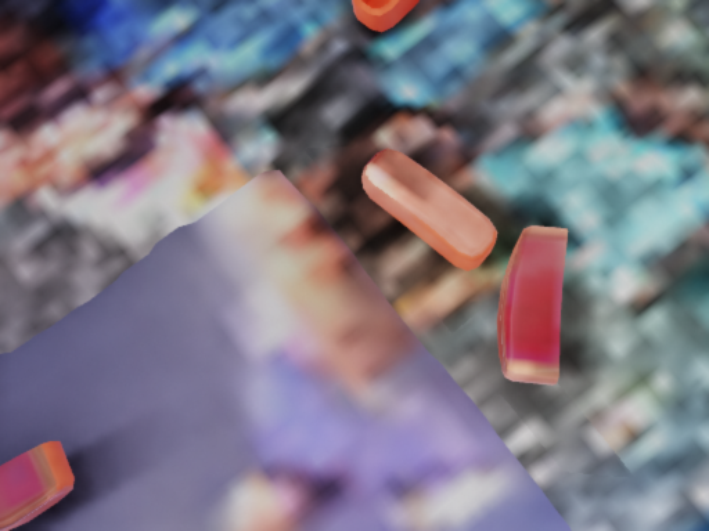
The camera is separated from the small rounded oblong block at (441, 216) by 15.7 centimeters.
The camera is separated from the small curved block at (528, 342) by 15.1 centimeters.
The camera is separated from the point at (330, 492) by 16.4 centimeters.
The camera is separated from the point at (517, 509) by 16.1 centimeters.
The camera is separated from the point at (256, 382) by 17.1 centimeters.
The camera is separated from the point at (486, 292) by 16.6 centimeters.
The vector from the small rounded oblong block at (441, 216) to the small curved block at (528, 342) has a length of 3.2 centimeters.
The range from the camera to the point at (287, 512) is 16.4 centimeters.
